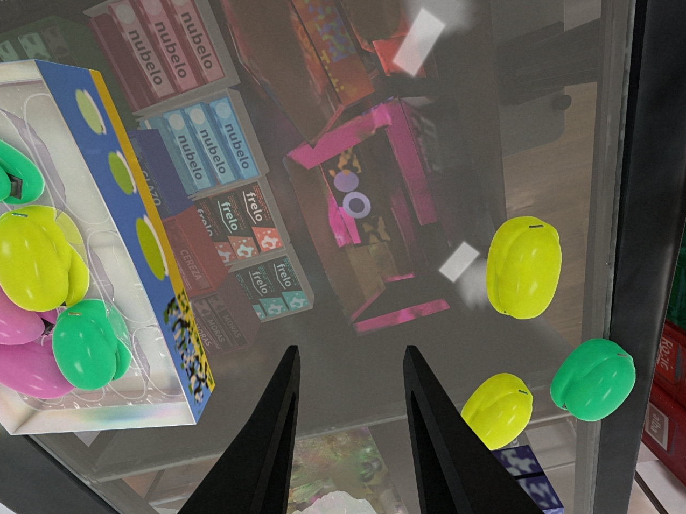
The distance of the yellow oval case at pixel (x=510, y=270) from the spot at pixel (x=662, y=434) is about 1826mm.
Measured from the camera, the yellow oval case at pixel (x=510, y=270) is 152mm away.
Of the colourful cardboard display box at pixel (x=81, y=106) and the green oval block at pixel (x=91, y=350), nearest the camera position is the colourful cardboard display box.
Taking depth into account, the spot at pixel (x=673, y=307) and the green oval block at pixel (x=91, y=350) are 1488mm apart.
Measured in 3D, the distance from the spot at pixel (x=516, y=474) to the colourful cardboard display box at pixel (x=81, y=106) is 350mm.
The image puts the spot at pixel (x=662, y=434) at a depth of 1250mm.
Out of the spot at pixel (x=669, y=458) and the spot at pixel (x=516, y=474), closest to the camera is the spot at pixel (x=516, y=474).
